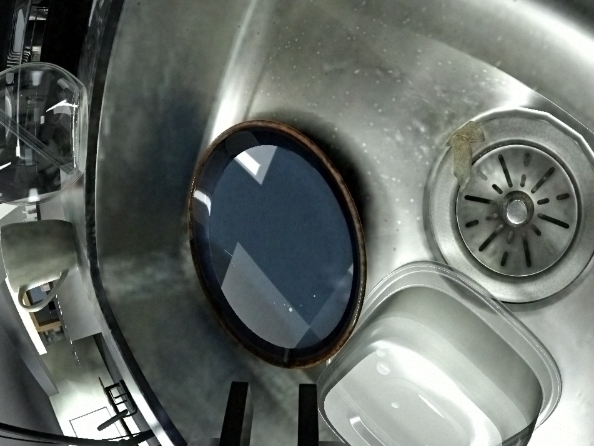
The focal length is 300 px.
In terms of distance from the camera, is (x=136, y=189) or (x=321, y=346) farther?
(x=136, y=189)

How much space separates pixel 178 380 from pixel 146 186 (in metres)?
0.199

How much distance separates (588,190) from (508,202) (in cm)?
5.7

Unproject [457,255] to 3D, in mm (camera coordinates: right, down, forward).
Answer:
(105, 21, 177)

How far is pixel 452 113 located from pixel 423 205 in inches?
2.47

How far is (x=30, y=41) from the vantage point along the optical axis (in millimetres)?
378

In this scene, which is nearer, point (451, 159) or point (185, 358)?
point (451, 159)

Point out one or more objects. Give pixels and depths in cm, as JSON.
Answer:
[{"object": "clear glass", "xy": [35, 98], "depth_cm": 13.8}, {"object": "dark blue plate", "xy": [287, 314], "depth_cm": 26.0}, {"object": "mug", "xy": [27, 268], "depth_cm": 26.7}, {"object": "sink drain strainer", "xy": [495, 216], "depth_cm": 17.0}]

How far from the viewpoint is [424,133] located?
176 mm

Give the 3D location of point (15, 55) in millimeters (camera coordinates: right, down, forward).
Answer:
(-394, -236, 243)

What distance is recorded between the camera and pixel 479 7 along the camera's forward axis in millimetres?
122

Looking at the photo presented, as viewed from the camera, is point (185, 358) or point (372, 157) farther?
point (185, 358)

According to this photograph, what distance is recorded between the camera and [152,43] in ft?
0.628

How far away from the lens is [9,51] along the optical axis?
0.728ft

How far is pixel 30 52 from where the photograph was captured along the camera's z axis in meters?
0.290

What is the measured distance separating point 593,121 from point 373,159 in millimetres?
149

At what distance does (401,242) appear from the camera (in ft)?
0.654

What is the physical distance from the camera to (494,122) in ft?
0.483
